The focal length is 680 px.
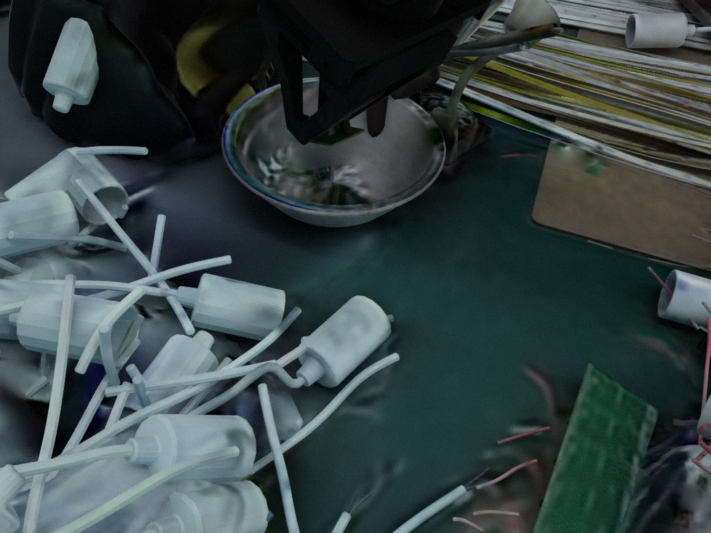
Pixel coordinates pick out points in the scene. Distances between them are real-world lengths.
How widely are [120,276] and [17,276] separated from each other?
0.049 meters

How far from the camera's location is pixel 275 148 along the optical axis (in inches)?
17.22

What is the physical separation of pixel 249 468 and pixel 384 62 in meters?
0.172

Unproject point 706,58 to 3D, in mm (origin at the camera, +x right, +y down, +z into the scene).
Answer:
(291, -173, 566)

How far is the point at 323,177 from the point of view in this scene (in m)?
0.431

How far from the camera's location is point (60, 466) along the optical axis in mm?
226

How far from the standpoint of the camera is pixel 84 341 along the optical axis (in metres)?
0.272

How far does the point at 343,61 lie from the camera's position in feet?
0.853

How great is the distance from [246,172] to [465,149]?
0.158 m

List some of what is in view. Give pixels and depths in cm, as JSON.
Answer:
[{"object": "brown cardboard sheet", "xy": [679, 213], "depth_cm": 43.0}]

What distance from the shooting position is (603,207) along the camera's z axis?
0.430m

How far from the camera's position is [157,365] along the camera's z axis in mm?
303

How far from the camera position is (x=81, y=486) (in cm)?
24.7

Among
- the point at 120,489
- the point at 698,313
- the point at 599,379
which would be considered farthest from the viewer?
the point at 698,313

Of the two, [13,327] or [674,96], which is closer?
[13,327]

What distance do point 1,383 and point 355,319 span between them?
155mm

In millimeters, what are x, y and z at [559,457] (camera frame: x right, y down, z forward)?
(87, 81, 289)

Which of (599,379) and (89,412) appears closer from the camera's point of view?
(89,412)
